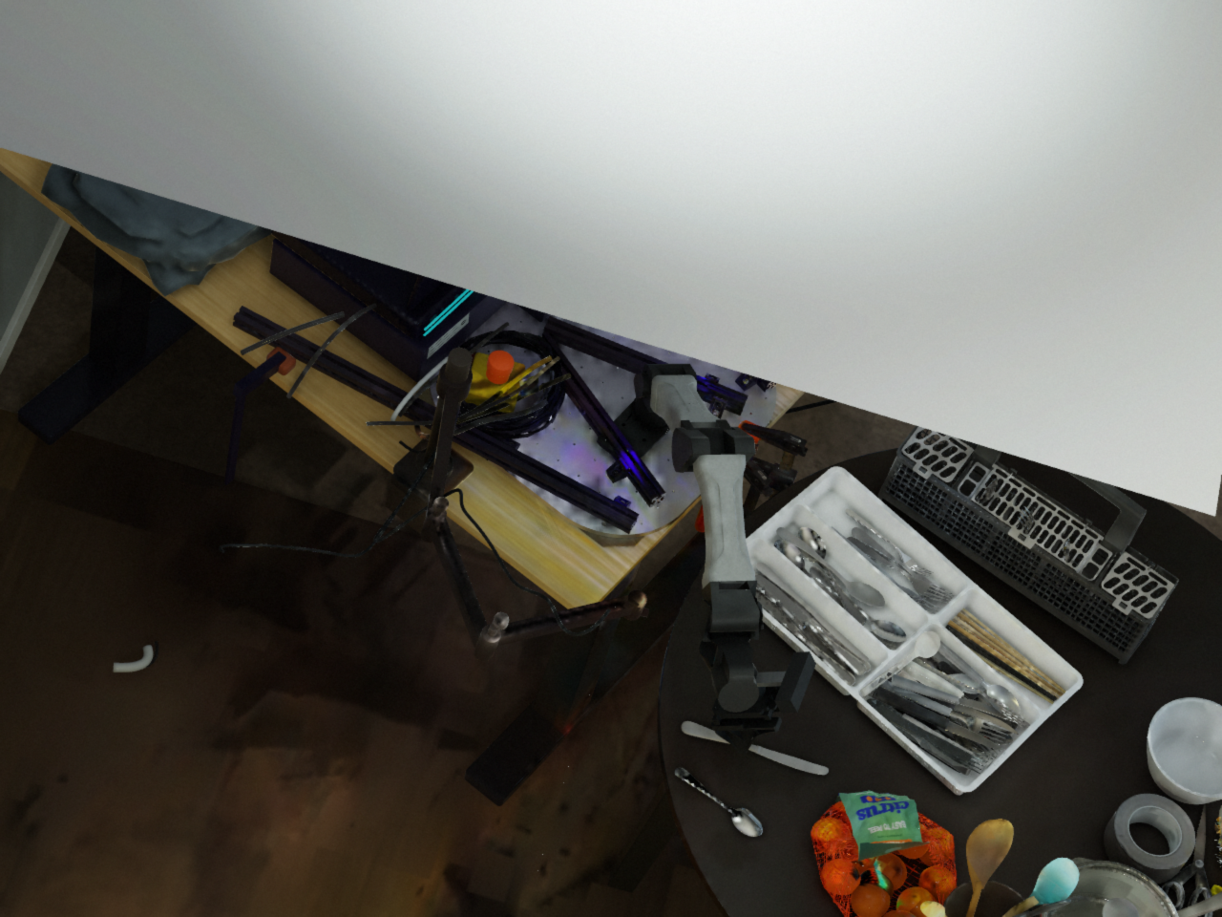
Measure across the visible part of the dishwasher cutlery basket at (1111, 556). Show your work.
Real size: about 46.2 cm
Edges: (909, 433), (1163, 606)
Apparent size = sqrt((1163 - 909)^2 + (606 - 433)^2) = 307 px
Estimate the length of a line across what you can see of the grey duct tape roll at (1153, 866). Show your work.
Real size: about 12.2 cm
Edges: (1112, 817), (1191, 854)
Apparent size = sqrt((1191 - 1112)^2 + (854 - 817)^2) = 87 px
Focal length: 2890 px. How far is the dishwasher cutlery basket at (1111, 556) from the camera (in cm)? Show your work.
Depth = focal length * real size / apparent size = 2890 * 46.2 / 307 = 434.9 cm
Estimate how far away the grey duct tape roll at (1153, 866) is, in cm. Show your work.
Depth = focal length * real size / apparent size = 2890 * 12.2 / 87 = 405.3 cm
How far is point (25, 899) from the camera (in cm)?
461.7
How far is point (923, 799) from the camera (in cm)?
414.8
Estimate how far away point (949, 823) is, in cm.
413.3
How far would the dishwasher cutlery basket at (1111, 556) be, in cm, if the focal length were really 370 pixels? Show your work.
Depth = focal length * real size / apparent size = 370 * 46.2 / 307 = 55.7 cm
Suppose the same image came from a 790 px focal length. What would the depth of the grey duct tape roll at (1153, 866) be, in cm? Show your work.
Depth = focal length * real size / apparent size = 790 * 12.2 / 87 = 110.8 cm
